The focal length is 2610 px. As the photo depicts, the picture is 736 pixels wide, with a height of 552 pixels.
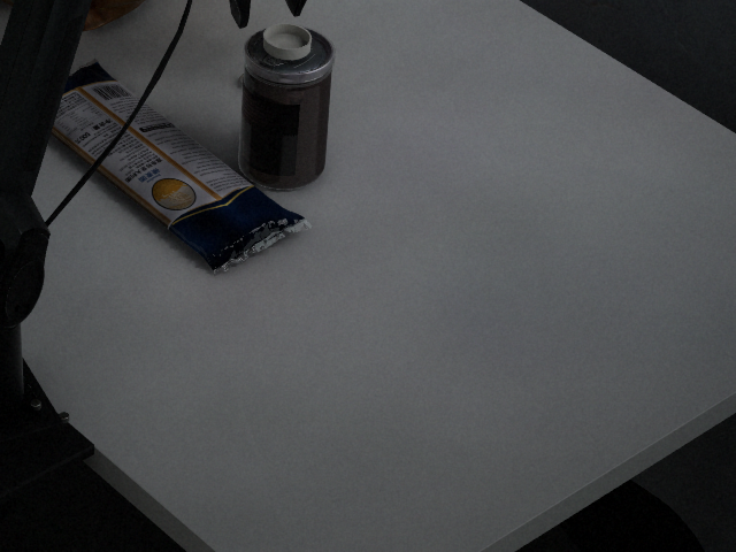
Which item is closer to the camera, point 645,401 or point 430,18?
point 645,401

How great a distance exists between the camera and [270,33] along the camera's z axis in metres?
2.14

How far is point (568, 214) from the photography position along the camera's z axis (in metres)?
2.19

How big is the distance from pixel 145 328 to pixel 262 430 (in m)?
0.15

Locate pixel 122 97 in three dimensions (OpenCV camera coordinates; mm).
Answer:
(-210, -153, 2241)

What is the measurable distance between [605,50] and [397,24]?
1.201ft

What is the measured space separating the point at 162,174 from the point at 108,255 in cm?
9.5

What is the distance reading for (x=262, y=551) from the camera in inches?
72.86

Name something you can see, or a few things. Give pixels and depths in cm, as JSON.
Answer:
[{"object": "dark can", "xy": [271, 154], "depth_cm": 216.0}]

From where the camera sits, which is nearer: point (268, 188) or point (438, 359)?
point (438, 359)

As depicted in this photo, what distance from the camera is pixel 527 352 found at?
2043mm

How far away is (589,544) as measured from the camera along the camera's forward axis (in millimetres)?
2897

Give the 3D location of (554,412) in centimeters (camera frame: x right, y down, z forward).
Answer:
(14.2, 10.4, 199.0)

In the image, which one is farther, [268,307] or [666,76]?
[666,76]

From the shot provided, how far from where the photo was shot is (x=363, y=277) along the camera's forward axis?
2.10 meters

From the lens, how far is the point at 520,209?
2.19 meters

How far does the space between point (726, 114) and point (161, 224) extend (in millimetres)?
712

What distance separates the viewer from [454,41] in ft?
7.81
